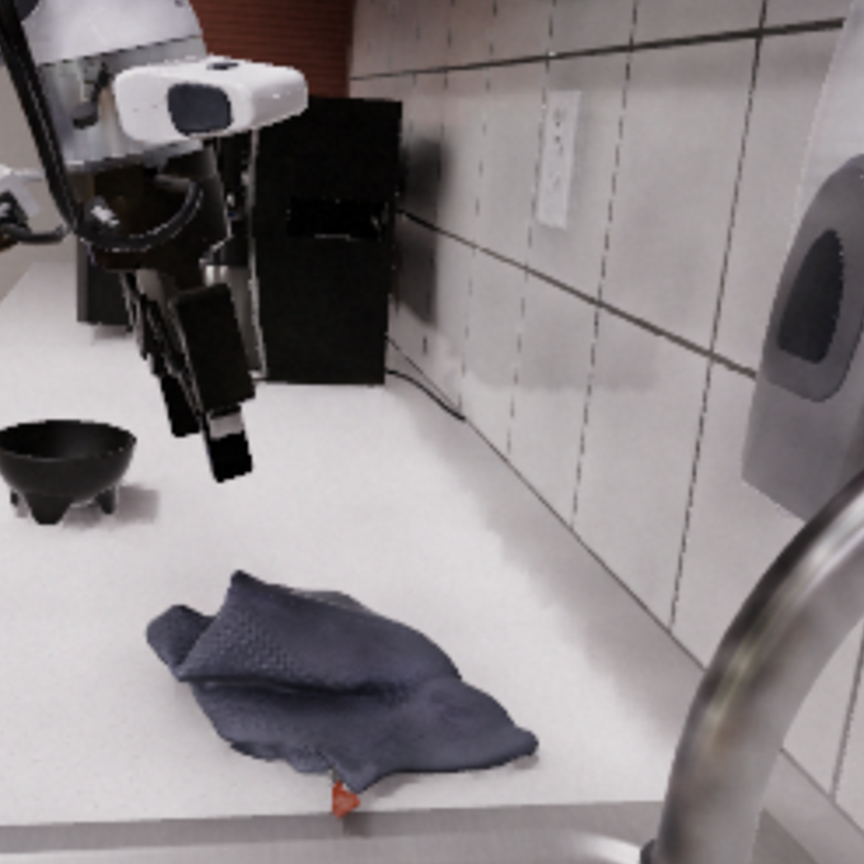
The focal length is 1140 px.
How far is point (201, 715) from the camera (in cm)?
66.1
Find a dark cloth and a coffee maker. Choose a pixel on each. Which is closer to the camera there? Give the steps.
Dark cloth: at (355, 680), depth ≈ 64.3 cm
Coffee maker: at (320, 169), depth ≈ 138.6 cm
Depths: 64.3 < 138.6
Closer to the camera: dark cloth
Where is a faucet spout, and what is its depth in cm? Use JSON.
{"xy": [778, 620], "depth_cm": 19.0}
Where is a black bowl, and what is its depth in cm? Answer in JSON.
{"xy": [40, 473], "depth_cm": 90.9}
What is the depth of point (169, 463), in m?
1.12
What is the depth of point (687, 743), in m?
0.20
